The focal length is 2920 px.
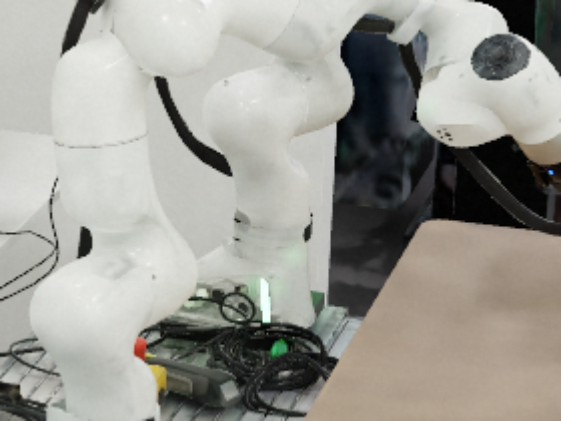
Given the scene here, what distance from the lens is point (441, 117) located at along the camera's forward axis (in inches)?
137.99

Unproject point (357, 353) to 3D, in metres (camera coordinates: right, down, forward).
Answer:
(0.104, 0.193, 3.924)

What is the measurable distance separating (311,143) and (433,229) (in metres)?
0.922

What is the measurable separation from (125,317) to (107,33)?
33.3 cm

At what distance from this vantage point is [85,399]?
3461 mm

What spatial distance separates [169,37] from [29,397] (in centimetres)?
94.0

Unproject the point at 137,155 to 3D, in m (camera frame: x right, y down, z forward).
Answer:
(-0.167, -0.064, 3.398)

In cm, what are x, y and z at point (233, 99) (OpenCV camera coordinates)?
(-6.7, -15.7, 412.5)

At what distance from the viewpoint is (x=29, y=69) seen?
5.381 meters

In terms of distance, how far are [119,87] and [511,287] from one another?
1.003m

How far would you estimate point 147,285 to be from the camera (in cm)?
343.8

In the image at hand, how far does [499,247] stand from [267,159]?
1.323ft

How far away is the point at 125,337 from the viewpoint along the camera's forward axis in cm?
341.1

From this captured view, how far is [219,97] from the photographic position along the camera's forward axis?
4.137 m

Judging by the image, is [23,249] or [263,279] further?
[23,249]

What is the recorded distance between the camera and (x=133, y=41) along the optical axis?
3.333m

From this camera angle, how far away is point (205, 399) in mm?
4075

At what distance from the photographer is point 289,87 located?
4.176 m

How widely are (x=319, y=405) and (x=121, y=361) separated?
0.414 metres
